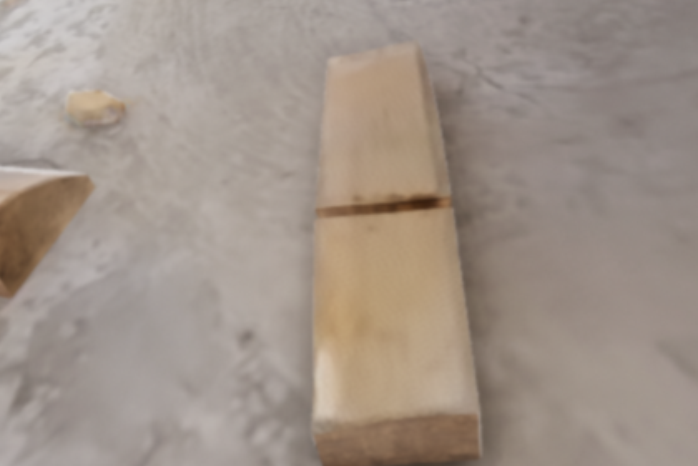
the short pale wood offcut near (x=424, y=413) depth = 140 mm
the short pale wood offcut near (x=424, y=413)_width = 40 mm
